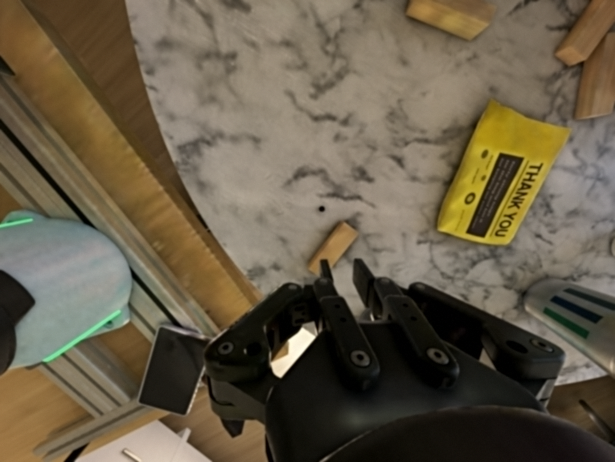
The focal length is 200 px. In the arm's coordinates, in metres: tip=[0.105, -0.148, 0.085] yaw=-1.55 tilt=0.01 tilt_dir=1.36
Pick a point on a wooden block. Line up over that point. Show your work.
Wooden block: at (346, 233)
Going straight down, the gripper lands at: (326, 235)
Error right in the picture ≈ 0.023 m
Error up in the picture ≈ 0.007 m
Picture right, in the arm's axes = (cos(yaw), sin(yaw)) = (cos(-1.55), sin(-1.55)) = (0.021, -1.000)
Picture up, in the arm's axes = (-sin(yaw), cos(yaw)) = (1.000, 0.021)
Move = error right × picture right + error up × picture up = 0.023 × (0.021, -1.000) + 0.007 × (1.000, 0.021) = (0.007, -0.023) m
New position = tip + move = (0.105, -0.148) + (0.007, -0.023) = (0.112, -0.171) m
Distance to move = √(0.007² + (-0.023)²) = 0.024 m
Lined up to begin with (within 0.02 m)? 0.024 ≥ 0.02, so no
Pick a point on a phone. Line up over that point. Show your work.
Phone: at (173, 363)
Going straight down, the gripper lands at: (326, 235)
Error right in the picture ≈ -0.224 m
Error up in the picture ≈ -0.198 m
Picture right, in the arm's axes = (cos(yaw), sin(yaw)) = (cos(-1.55), sin(-1.55)) = (0.021, -1.000)
Picture up, in the arm's axes = (-sin(yaw), cos(yaw)) = (1.000, 0.021)
Move = error right × picture right + error up × picture up = -0.224 × (0.021, -1.000) + (-0.198) × (1.000, 0.021) = (-0.203, 0.220) m
New position = tip + move = (0.105, -0.148) + (-0.203, 0.220) = (-0.098, 0.072) m
Distance to move = √((-0.203)² + 0.220²) = 0.299 m
Lined up to begin with (within 0.02 m)? 0.299 ≥ 0.02, so no
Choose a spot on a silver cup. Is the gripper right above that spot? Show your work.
Silver cup: at (583, 313)
Going straight down, the gripper lands at: (326, 235)
Error right in the picture ≈ 0.291 m
Error up in the picture ≈ -0.072 m
Picture right, in the arm's axes = (cos(yaw), sin(yaw)) = (cos(-1.55), sin(-1.55)) = (0.021, -1.000)
Picture up, in the arm's axes = (-sin(yaw), cos(yaw)) = (1.000, 0.021)
Move = error right × picture right + error up × picture up = 0.291 × (0.021, -1.000) + (-0.072) × (1.000, 0.021) = (-0.066, -0.293) m
New position = tip + move = (0.105, -0.148) + (-0.066, -0.293) = (0.039, -0.441) m
Distance to move = √((-0.066)² + (-0.293)²) = 0.300 m
Lined up (within 0.02 m)? 0.300 ≥ 0.02, so no
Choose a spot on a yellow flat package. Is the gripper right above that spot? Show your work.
Yellow flat package: at (496, 158)
Going straight down, the gripper lands at: (326, 235)
Error right in the picture ≈ 0.187 m
Error up in the picture ≈ 0.098 m
Picture right, in the arm's axes = (cos(yaw), sin(yaw)) = (cos(-1.55), sin(-1.55)) = (0.021, -1.000)
Picture up, in the arm's axes = (-sin(yaw), cos(yaw)) = (1.000, 0.021)
Move = error right × picture right + error up × picture up = 0.187 × (0.021, -1.000) + 0.098 × (1.000, 0.021) = (0.102, -0.185) m
New position = tip + move = (0.105, -0.148) + (0.102, -0.185) = (0.207, -0.333) m
Distance to move = √(0.102² + (-0.185)²) = 0.211 m
Lined up (within 0.02 m)? 0.211 ≥ 0.02, so no
